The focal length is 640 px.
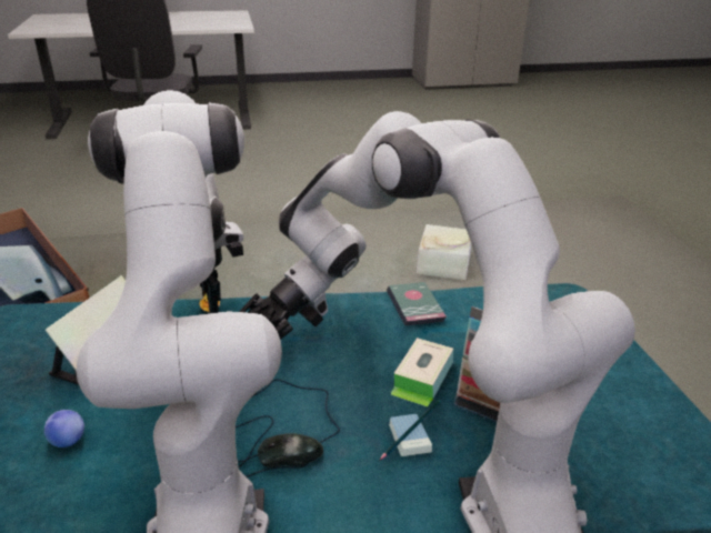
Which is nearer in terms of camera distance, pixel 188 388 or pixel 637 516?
pixel 188 388

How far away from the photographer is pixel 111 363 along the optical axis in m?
0.771

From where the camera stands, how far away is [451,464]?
1.133 meters

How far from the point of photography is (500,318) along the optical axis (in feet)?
2.707

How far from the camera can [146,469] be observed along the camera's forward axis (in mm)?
1115

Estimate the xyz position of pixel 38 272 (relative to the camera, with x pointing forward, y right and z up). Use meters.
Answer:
(2.477, -1.228, -0.024)

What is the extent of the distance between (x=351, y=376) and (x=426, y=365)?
0.157 m

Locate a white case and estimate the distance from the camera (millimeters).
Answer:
[448, 259], 3023 millimeters

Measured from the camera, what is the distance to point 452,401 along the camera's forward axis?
1.272 meters

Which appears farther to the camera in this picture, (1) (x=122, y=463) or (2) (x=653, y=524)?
(1) (x=122, y=463)

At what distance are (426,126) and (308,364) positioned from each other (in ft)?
2.052

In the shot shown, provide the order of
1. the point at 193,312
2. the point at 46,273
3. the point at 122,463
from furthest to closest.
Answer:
the point at 46,273
the point at 193,312
the point at 122,463

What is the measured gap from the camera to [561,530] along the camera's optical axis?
0.921 m

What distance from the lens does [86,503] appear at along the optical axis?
3.450ft

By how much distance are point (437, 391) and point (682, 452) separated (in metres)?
0.458

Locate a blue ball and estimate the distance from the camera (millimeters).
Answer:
(69, 428), 1125 millimeters

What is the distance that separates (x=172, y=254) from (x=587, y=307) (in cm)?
54.6

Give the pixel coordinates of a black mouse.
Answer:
[289,445]

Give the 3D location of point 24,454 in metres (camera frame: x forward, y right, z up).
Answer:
(1.139, -0.588, -0.335)

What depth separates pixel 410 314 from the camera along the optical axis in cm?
149.3
